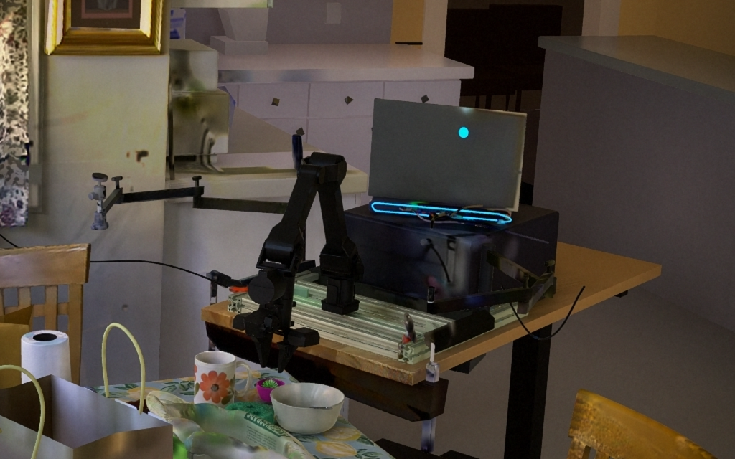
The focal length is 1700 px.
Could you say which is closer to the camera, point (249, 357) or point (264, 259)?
point (264, 259)

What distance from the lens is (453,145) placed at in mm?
3967

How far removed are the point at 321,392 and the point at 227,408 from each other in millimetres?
198

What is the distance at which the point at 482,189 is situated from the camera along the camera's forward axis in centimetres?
398.4

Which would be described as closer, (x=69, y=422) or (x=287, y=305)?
(x=69, y=422)

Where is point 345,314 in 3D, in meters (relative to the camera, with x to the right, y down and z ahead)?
(-0.049, 0.190, 3.804)

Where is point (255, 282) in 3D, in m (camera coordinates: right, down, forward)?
(-0.221, 0.104, 3.357)

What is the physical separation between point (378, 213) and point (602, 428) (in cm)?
115.5

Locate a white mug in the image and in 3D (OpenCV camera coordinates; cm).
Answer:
(218, 373), at (-29.6, 28.6, 339.2)

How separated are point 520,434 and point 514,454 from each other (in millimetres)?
65

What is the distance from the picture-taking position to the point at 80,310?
380.5 cm

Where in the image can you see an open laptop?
[459,174]

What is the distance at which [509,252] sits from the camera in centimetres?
396.2

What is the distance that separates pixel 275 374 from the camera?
143.45 inches

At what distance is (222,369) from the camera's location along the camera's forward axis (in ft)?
11.131

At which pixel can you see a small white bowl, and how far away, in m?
[295,395], 3.399 m

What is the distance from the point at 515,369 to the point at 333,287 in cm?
99.9

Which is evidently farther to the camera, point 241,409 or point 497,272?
point 497,272

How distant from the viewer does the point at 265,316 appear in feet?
11.177

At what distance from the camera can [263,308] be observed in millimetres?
3439
